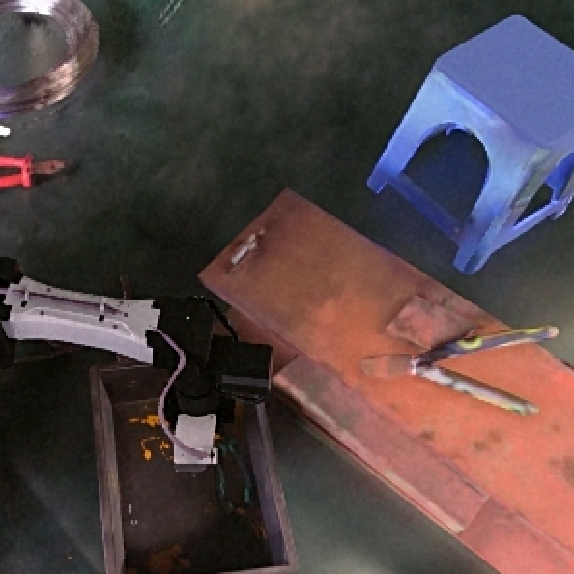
how far between the surface at 290,215 and the surface at 285,312
Answer: 6.8 inches
camera to the surface at 294,561 distance pls
Answer: 28.7 inches
Between the surface at 290,215 and the surface at 201,364, which is nearer the lens?
Answer: the surface at 201,364
Is the surface at 441,414 in excess of 80 inches from the lens?
Answer: no
What depth would a depth sensor at the camera report for the surface at 474,360?
Answer: 33.7 inches
